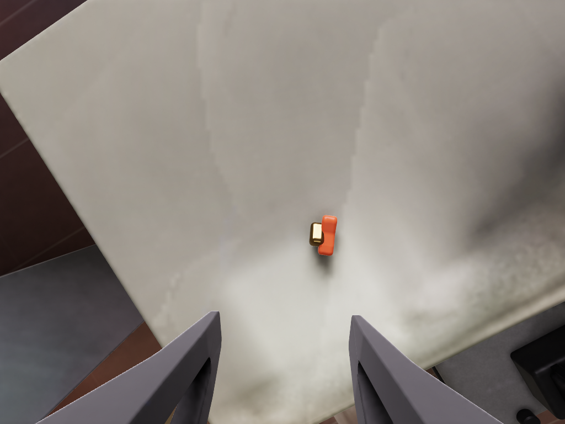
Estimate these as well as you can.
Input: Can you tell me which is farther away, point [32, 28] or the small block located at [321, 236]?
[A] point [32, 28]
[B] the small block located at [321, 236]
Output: A
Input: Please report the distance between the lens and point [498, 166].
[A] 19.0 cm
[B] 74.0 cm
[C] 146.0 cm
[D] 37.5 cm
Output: A
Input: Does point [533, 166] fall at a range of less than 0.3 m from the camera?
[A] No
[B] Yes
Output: B
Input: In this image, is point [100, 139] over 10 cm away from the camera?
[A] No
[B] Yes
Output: B
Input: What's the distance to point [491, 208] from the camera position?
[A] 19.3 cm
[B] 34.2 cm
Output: A
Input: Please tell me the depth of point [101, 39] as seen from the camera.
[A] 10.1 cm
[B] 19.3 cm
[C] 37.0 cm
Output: B
